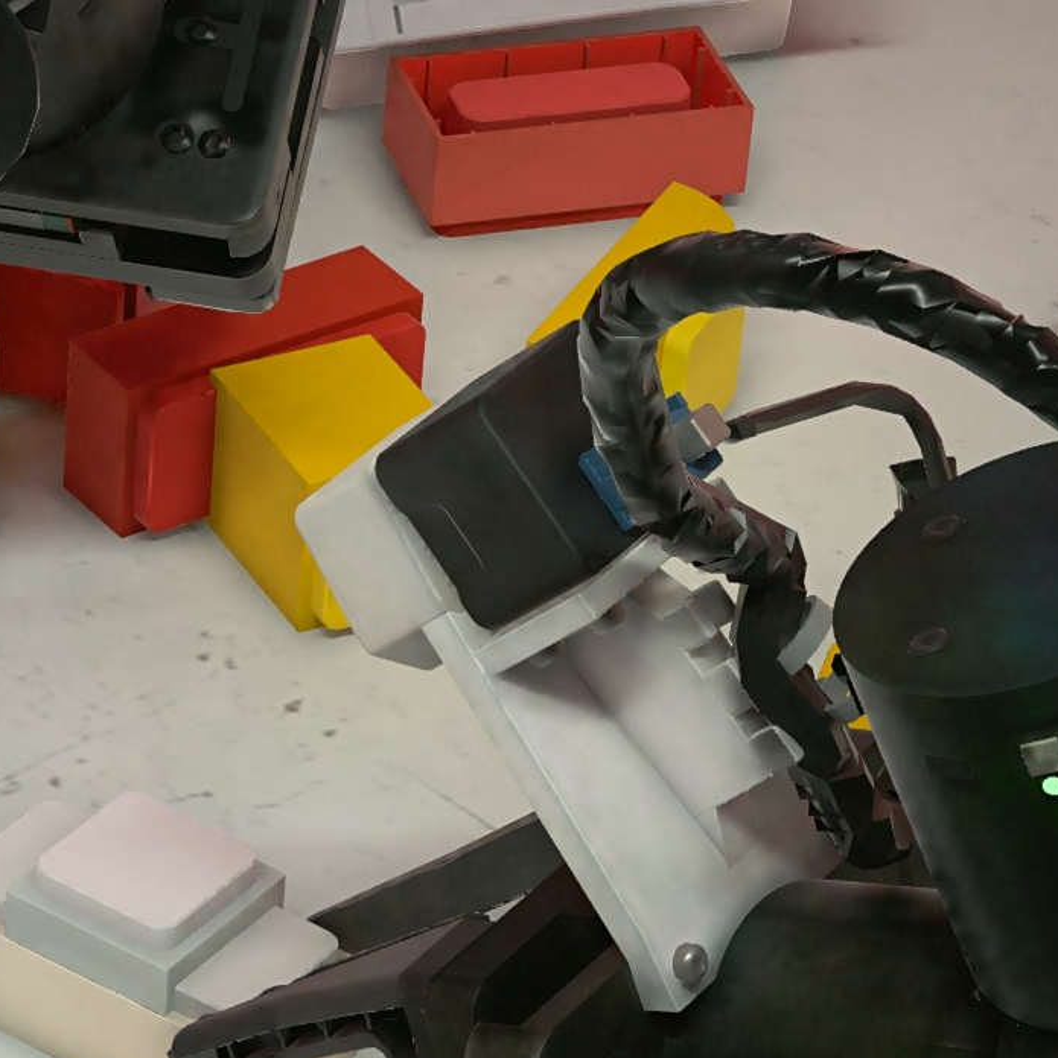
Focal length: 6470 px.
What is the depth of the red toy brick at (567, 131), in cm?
124.5
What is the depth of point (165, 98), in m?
1.037
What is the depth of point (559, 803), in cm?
92.4
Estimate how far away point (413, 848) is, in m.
1.079
